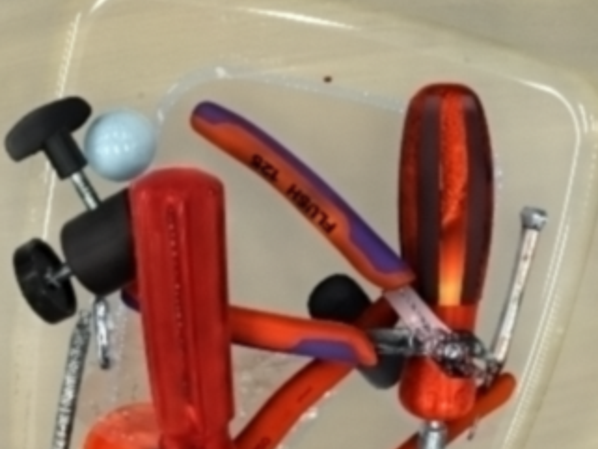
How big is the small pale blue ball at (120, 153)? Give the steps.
True size ≈ 2.4 cm
Edges: (120, 108), (120, 182)
Size in the image = 182 - 108 = 74 px
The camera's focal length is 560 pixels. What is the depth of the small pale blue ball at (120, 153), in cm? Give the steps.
Depth = focal length · true size / size in the image = 560 · 2.4 / 74 = 18.2 cm
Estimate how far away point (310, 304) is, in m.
0.193
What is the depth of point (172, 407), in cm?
16.5
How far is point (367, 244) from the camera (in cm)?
16.8
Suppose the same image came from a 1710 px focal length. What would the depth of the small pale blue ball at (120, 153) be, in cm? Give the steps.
Depth = focal length · true size / size in the image = 1710 · 2.4 / 74 = 55.5 cm
